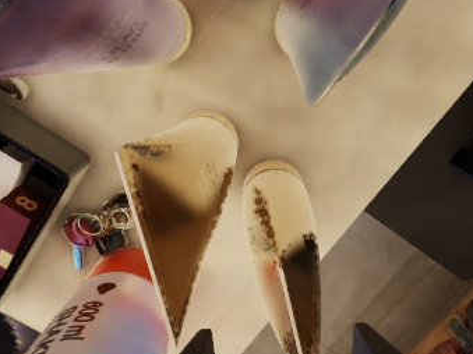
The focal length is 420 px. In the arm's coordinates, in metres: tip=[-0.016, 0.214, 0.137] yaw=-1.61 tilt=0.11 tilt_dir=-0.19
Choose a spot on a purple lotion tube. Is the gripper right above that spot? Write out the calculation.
Purple lotion tube: at (144, 27)
Going straight down, the gripper lands at: (260, 148)
Gap right in the image ≈ -0.050 m
Gap up in the image ≈ 0.083 m
Image right, in the arm's axes = (cos(yaw), sin(yaw)) = (cos(-1.61), sin(-1.61)) = (-0.039, -0.999)
Image up, in the arm's axes = (-sin(yaw), cos(yaw)) = (0.999, -0.039)
Move = gap right × image right + gap up × image up = -0.050 × (-0.039, -0.999) + 0.083 × (0.999, -0.039) = (0.085, 0.047) m
Goal = tip + move = (-0.016, 0.214) + (0.085, 0.047) = (0.069, 0.261) m
Distance to move = √(0.085² + 0.047²) = 0.097 m
Lined up (within 0.02 m)? 0.097 ≥ 0.02, so no
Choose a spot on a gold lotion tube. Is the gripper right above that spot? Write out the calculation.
Gold lotion tube: at (169, 194)
Going straight down, the gripper lands at: (260, 148)
Gap right in the image ≈ -0.036 m
Gap up in the image ≈ 0.024 m, ignoring height (the point only appears below the landing spot because of the viewpoint)
Image right, in the arm's axes = (cos(yaw), sin(yaw)) = (cos(-1.61), sin(-1.61)) = (-0.039, -0.999)
Image up, in the arm's axes = (-sin(yaw), cos(yaw)) = (0.999, -0.039)
Move = gap right × image right + gap up × image up = -0.036 × (-0.039, -0.999) + 0.024 × (0.999, -0.039) = (0.025, 0.035) m
Goal = tip + move = (-0.016, 0.214) + (0.025, 0.035) = (0.009, 0.249) m
Distance to move = √(0.025² + 0.035²) = 0.043 m
Lined up (within 0.02 m)? 0.043 ≥ 0.02, so no
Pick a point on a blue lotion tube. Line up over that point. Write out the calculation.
Blue lotion tube: at (348, 9)
Going straight down, the gripper lands at: (260, 148)
Gap right in the image ≈ 0.027 m
Gap up in the image ≈ 0.081 m
Image right, in the arm's axes = (cos(yaw), sin(yaw)) = (cos(-1.61), sin(-1.61)) = (-0.039, -0.999)
Image up, in the arm's axes = (-sin(yaw), cos(yaw)) = (0.999, -0.039)
Move = gap right × image right + gap up × image up = 0.027 × (-0.039, -0.999) + 0.081 × (0.999, -0.039) = (0.080, -0.030) m
Goal = tip + move = (-0.016, 0.214) + (0.080, -0.030) = (0.064, 0.184) m
Distance to move = √(0.080² + (-0.030)²) = 0.085 m
Lined up already (within 0.02 m)? 0.085 ≥ 0.02, so no
